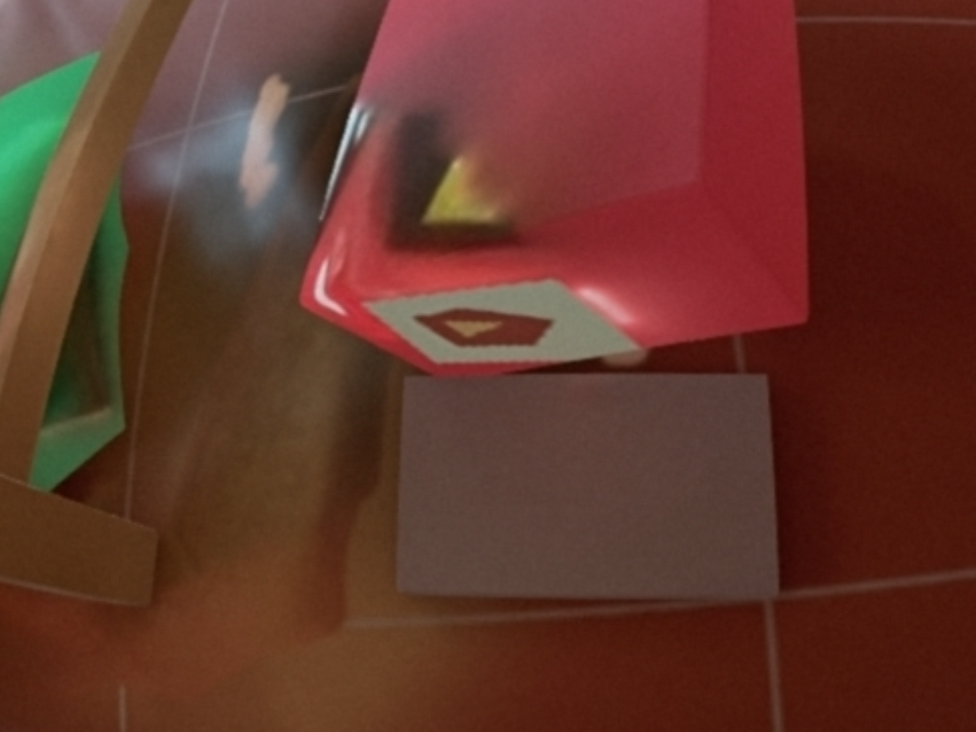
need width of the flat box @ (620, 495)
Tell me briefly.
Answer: Best guess: 3.5 inches.
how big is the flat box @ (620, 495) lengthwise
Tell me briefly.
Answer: It's 5.9 inches long.
